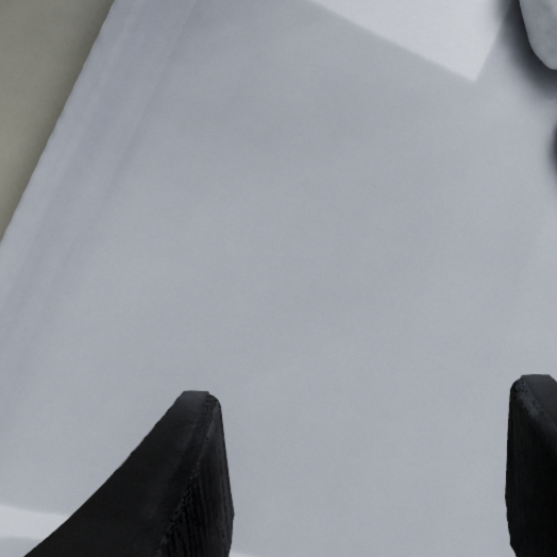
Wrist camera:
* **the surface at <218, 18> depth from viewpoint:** 20.7 centimeters.
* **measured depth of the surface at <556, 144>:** 21.3 centimeters.
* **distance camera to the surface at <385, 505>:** 20.4 centimeters.
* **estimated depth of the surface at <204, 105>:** 20.5 centimeters.
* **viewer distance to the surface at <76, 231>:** 19.9 centimeters.
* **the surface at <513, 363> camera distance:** 20.9 centimeters.
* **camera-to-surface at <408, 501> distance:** 20.4 centimeters.
